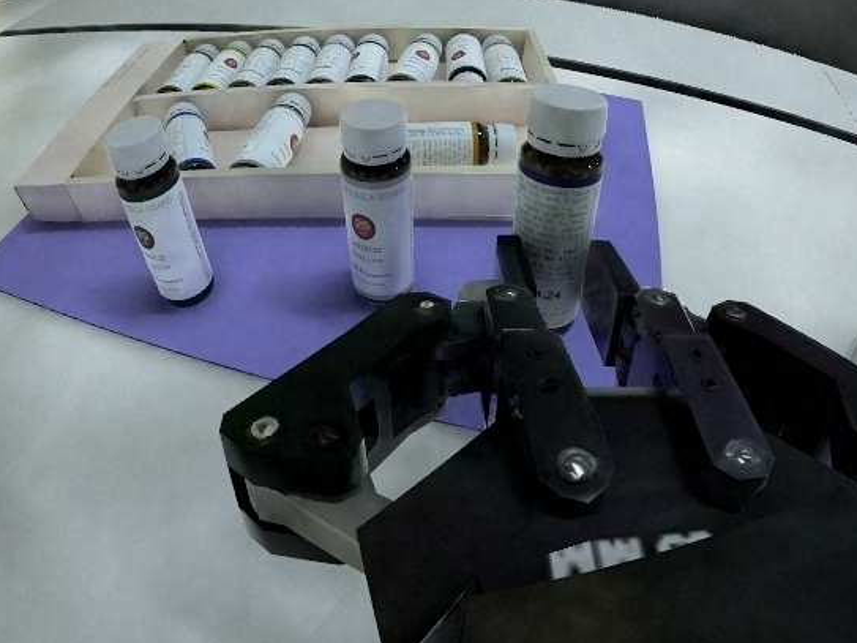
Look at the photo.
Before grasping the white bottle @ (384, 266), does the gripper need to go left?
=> yes
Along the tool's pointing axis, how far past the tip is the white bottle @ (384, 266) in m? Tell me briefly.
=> Still 0.029 m.
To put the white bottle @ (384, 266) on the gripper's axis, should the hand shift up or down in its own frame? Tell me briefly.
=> Move the gripper down.
